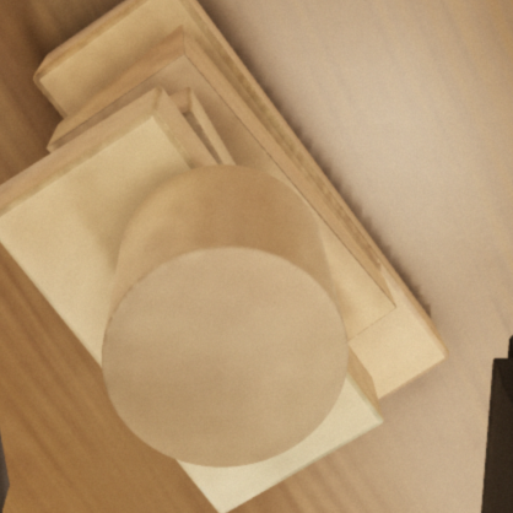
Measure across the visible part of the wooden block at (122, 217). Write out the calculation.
Real size ≈ 3.2 cm
Endpoints: (36, 287), (207, 149)
Size in the image = √((207 - 36)² + (287 - 149)²) = 220 px
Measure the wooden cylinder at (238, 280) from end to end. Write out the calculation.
Real size ≈ 4.0 cm
Endpoints: (204, 466), (259, 170)
Size in the image = √((259 - 204)² + (466 - 170)²) = 301 px
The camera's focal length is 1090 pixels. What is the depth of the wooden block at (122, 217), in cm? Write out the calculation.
Depth = focal length × real size / size in the image = 1090 × 3.2 / 220 = 15.9 cm
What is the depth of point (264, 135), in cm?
18.9
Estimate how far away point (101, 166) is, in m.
0.151
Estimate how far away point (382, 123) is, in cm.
20.9
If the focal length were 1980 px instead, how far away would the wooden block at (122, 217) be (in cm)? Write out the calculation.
Depth = focal length × real size / size in the image = 1980 × 3.2 / 220 = 28.8 cm
